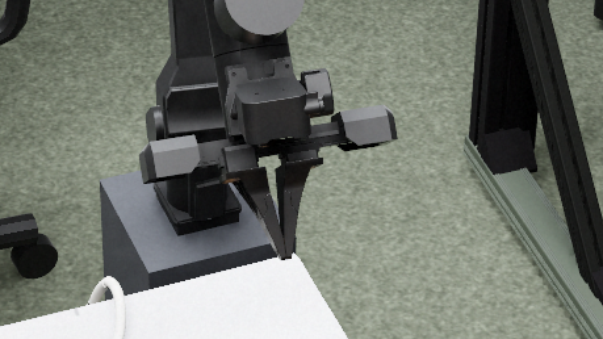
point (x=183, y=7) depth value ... 2.08 m
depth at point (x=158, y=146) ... 1.77 m
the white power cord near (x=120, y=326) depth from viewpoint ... 2.08 m
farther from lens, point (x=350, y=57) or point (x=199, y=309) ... point (x=350, y=57)
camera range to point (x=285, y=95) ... 1.74 m
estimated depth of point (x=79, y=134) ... 3.38 m
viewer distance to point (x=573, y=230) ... 3.08 m
